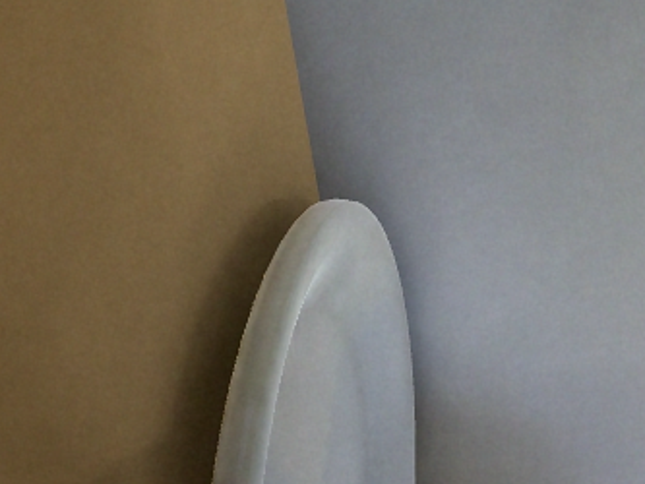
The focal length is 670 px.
Is the camera closer to the surface at (179, 295) than to the surface at (429, 51)?
Yep.
Is the camera closer to the surface at (392, 295) than to the surface at (16, 148)?
Nope.
Is the camera closer to the surface at (504, 169) than to the surface at (494, 479)?
Yep.
Tell me how far into the scene the surface at (560, 150) sits, measured from the camera. Roughly is fine.
25cm.
Distance from the surface at (392, 295) to the surface at (179, 295)? Roughly is fine.
13cm.
